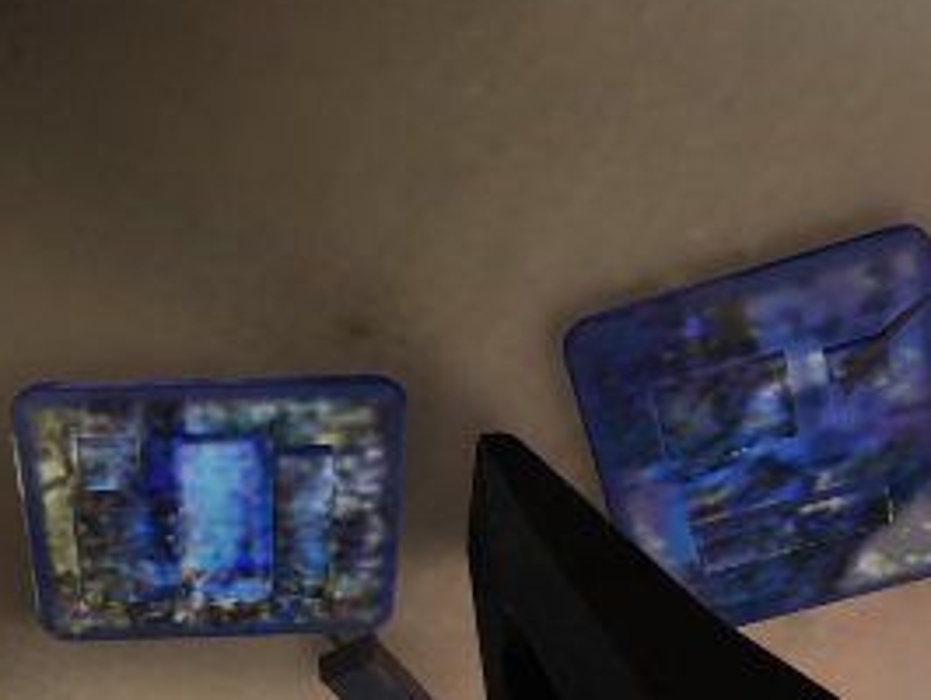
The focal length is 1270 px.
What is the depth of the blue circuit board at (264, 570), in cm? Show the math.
Actual size ≈ 3.3 cm
Opposite edges: (35, 603), (398, 551)
Size in pixels = √((398 − 35)² + (603 − 551)²) = 367 px
Distance = focal length × actual size ÷ size in pixels = 1270 × 3.3 ÷ 367 = 11.4 cm
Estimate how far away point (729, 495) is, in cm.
11.1
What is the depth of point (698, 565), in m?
0.115
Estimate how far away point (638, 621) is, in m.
0.076
